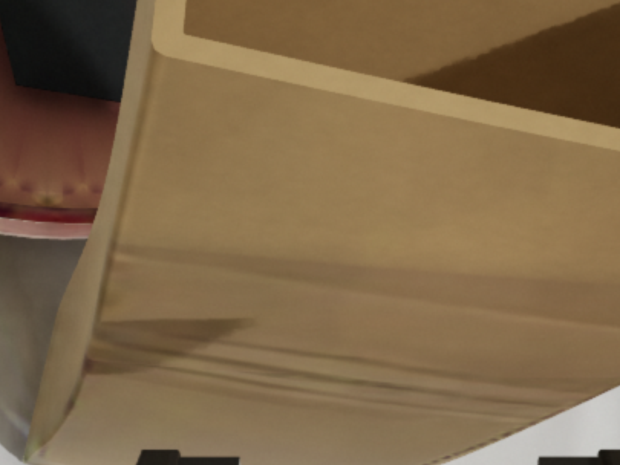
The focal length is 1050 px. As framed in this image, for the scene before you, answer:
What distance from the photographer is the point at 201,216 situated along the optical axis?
0.453 ft

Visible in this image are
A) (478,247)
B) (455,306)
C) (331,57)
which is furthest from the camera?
(331,57)

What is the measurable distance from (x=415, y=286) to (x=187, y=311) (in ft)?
0.129

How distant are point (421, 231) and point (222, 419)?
0.118 meters

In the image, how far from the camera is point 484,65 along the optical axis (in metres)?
0.193

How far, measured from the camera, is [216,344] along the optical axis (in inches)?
7.41

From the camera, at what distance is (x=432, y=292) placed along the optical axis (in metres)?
0.159

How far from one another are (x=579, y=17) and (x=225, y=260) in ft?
0.250

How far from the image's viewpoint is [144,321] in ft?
0.589

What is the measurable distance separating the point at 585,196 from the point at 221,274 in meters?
0.056

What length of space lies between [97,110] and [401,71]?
20.7cm

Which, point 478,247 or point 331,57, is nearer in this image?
point 478,247

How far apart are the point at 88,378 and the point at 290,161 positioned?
11.4 centimetres

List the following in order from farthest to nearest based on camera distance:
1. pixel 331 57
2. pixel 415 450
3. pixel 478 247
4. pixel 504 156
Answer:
pixel 415 450 → pixel 331 57 → pixel 478 247 → pixel 504 156

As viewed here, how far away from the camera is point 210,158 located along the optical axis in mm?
123

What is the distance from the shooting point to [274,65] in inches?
4.20

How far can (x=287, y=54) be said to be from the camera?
0.636 ft

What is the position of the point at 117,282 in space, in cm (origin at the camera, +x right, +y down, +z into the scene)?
(-3.0, 0.8, 16.3)

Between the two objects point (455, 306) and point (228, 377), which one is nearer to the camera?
point (455, 306)

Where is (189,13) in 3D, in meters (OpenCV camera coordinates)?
(-0.021, -0.038, 0.184)

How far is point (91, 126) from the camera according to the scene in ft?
1.239

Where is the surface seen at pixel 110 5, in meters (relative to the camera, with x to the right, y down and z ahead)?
(-0.070, -0.080, 0.379)
